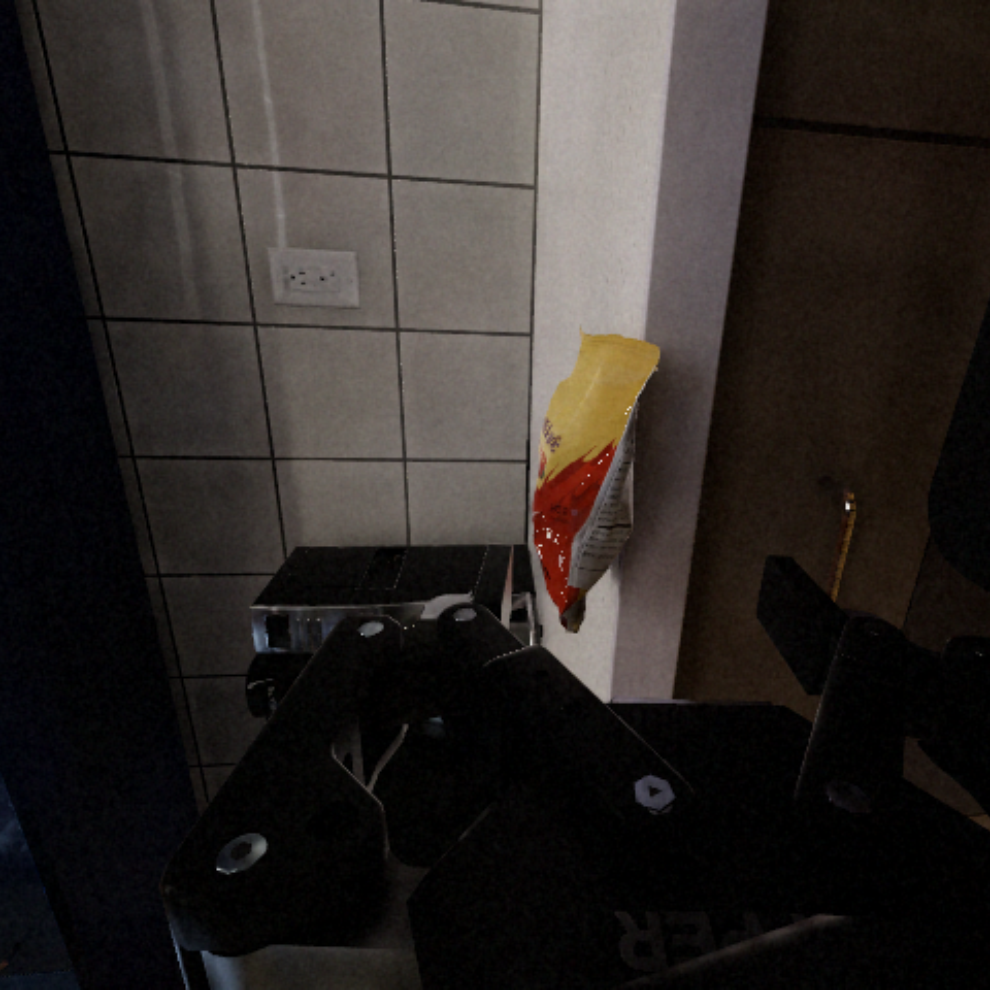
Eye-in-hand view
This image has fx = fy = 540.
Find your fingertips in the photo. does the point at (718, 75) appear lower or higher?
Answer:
Higher.
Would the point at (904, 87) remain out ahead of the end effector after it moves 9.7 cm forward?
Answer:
Yes.
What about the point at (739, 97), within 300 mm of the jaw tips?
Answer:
Yes.
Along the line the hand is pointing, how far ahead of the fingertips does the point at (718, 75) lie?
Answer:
Around 3.7 in.
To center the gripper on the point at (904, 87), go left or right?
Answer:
Right.
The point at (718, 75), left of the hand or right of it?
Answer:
Right.
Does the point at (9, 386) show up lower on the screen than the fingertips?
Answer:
No.
